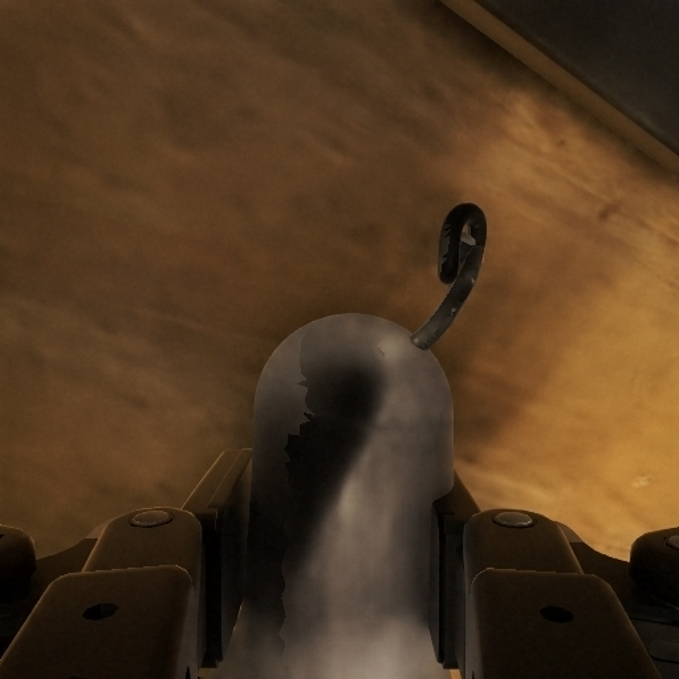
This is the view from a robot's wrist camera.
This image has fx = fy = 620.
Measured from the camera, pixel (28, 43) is 96 millimeters away.
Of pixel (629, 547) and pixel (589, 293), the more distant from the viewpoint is pixel (629, 547).
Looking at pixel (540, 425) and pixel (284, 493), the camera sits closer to pixel (284, 493).
